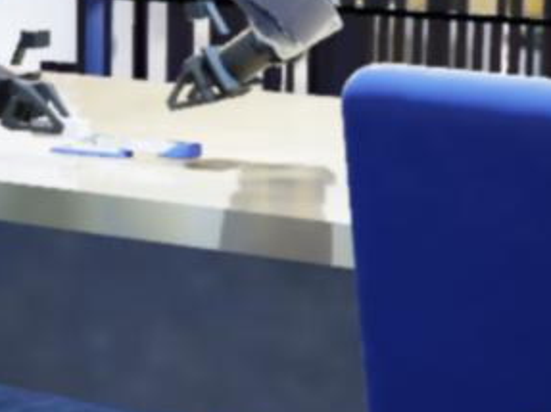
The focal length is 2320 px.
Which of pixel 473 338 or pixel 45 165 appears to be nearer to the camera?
pixel 473 338

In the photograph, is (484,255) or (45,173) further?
(45,173)

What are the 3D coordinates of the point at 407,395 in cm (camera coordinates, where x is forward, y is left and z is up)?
(202.0, -11.5, -16.5)

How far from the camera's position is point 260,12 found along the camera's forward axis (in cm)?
258.2

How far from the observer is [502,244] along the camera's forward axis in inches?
75.01

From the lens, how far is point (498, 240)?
6.256 feet

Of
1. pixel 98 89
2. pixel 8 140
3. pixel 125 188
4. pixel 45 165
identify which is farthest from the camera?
pixel 98 89

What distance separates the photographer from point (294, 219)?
276.4 cm

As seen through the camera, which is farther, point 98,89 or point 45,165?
point 98,89

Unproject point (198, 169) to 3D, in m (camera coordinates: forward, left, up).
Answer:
(3.161, 0.105, 0.050)

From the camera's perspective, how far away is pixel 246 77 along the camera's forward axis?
10.174 ft

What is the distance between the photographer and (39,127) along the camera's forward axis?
10.327 feet

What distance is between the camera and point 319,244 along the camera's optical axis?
2.75 meters

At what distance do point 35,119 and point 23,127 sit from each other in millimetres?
20

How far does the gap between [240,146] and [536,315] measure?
1.55m

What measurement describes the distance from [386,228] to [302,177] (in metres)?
1.12

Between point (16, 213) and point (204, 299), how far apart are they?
2.066 feet

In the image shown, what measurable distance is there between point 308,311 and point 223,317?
0.16 metres

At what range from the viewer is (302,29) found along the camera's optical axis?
2.60 metres

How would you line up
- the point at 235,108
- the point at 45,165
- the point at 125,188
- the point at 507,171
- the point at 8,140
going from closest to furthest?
1. the point at 507,171
2. the point at 125,188
3. the point at 45,165
4. the point at 8,140
5. the point at 235,108

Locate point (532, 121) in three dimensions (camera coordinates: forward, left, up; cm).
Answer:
(185.2, -20.5, 6.7)

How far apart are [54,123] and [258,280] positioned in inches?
20.36

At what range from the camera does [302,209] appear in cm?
282.3
